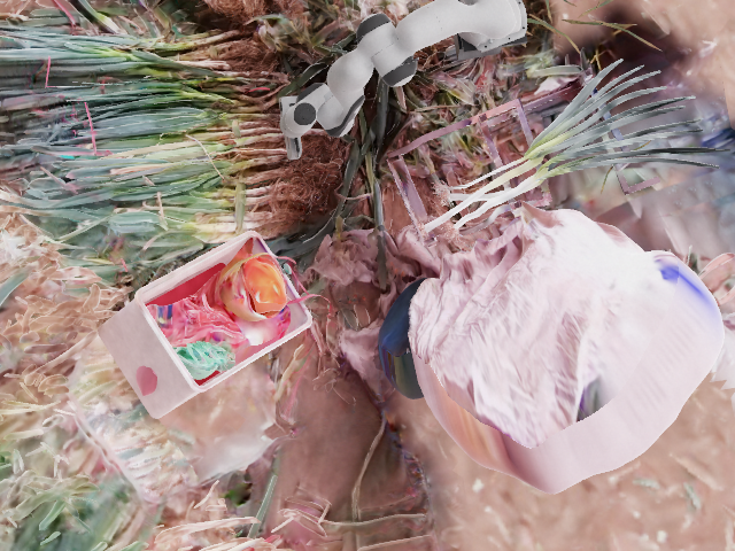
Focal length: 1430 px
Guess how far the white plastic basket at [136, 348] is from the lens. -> About 4.26m
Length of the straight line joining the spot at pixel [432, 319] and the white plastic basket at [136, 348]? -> About 0.91m
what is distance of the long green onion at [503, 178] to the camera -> About 4.49m
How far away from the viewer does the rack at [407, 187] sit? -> About 4.55m
